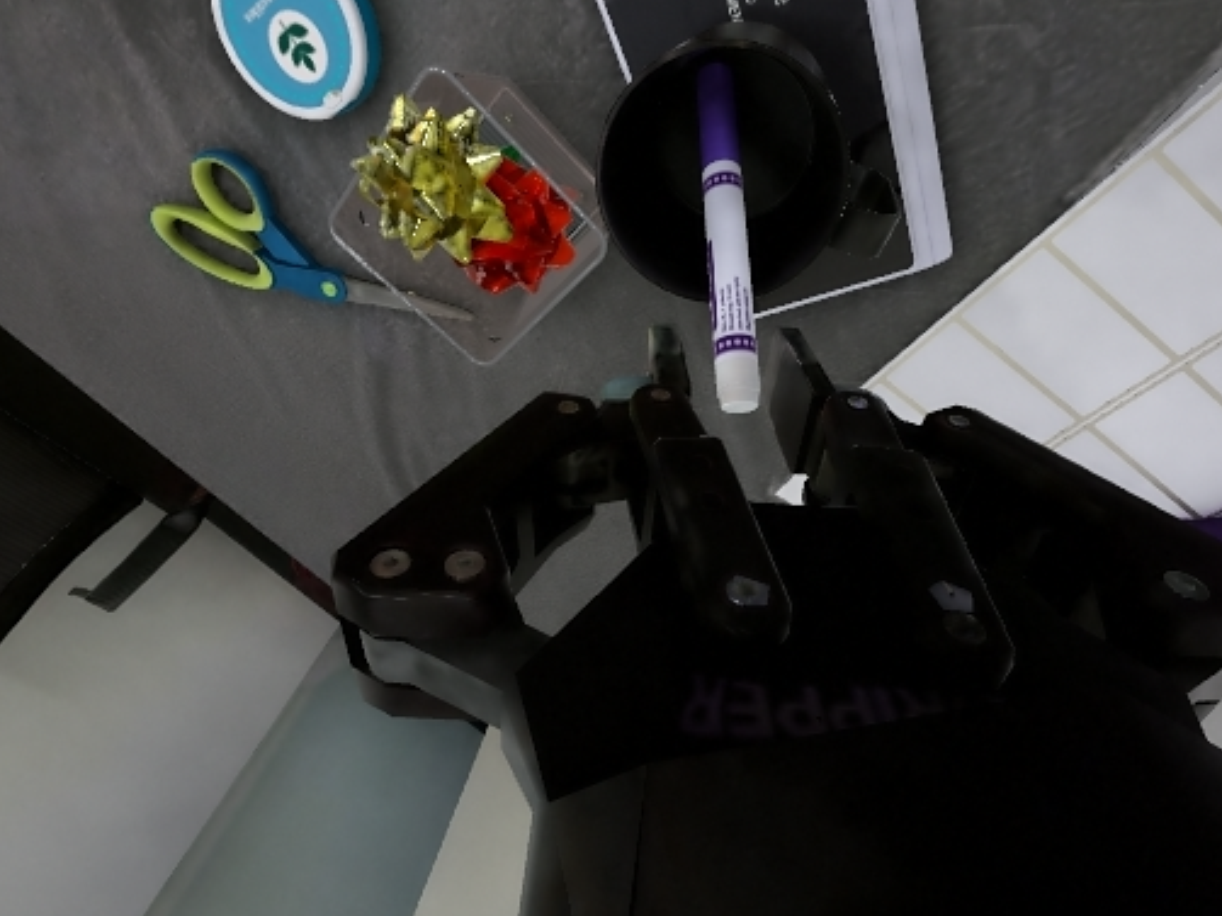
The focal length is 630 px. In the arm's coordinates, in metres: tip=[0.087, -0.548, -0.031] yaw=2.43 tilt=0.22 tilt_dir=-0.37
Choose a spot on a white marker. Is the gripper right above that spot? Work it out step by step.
White marker: at (739, 300)
Going straight down, the gripper lands at: (735, 284)
Offset right in the picture ≈ 0.002 m
Offset up in the picture ≈ -0.004 m
Picture right, in the arm's axes = (cos(yaw), sin(yaw)) = (cos(2.43), sin(2.43)) = (-0.757, 0.653)
Picture up, in the arm's axes = (-sin(yaw), cos(yaw)) = (-0.653, -0.757)
Move = offset right · picture right + offset up · picture up = 0.002 · (-0.757, 0.653) + (-0.004) · (-0.653, -0.757) = (0.001, 0.004) m
New position = tip + move = (0.087, -0.548) + (0.001, 0.004) = (0.088, -0.544) m
Distance to move = √(0.001² + 0.004²) = 0.004 m
Lined up (within 0.02 m)? 0.004 < 0.02, so yes
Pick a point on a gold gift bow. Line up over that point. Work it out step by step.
Gold gift bow: at (409, 173)
Going straight down, the gripper lands at: (735, 284)
Offset right in the picture ≈ -0.134 m
Offset up in the picture ≈ 0.013 m
Picture right, in the arm's axes = (cos(yaw), sin(yaw)) = (cos(2.43), sin(2.43)) = (-0.757, 0.653)
Picture up, in the arm's axes = (-sin(yaw), cos(yaw)) = (-0.653, -0.757)
Move = offset right · picture right + offset up · picture up = -0.134 · (-0.757, 0.653) + 0.013 · (-0.653, -0.757) = (0.093, -0.097) m
New position = tip + move = (0.087, -0.548) + (0.093, -0.097) = (0.180, -0.645) m
Distance to move = √(0.093² + (-0.097)²) = 0.134 m
Lined up to begin with (within 0.02 m)? 0.134 ≥ 0.02, so no
